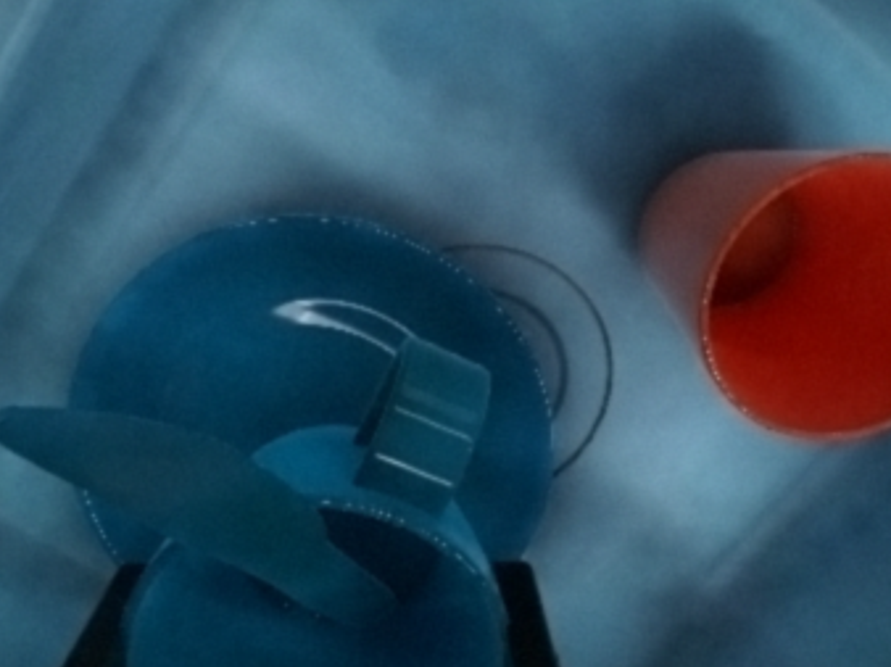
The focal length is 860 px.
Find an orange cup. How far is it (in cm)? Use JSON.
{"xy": [781, 328], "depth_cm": 15.6}
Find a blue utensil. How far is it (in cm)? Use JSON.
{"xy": [235, 512], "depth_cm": 10.8}
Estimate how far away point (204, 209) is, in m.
0.166
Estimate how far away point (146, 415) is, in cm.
17.8
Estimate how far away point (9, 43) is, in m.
0.101
